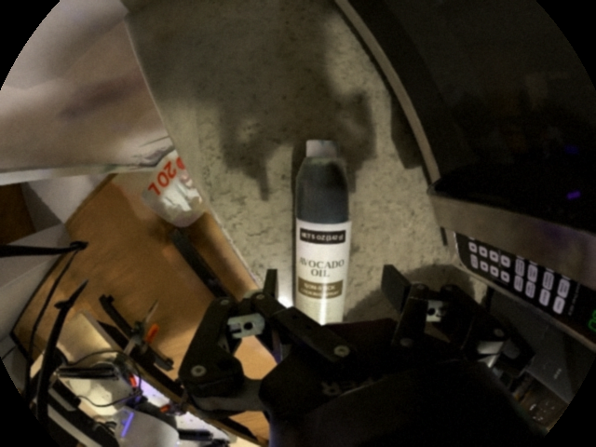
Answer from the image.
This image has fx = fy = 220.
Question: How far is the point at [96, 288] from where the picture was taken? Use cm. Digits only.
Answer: 102.9

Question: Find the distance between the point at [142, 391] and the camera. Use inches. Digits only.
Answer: 12.7

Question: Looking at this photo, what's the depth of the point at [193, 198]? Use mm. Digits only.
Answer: 827

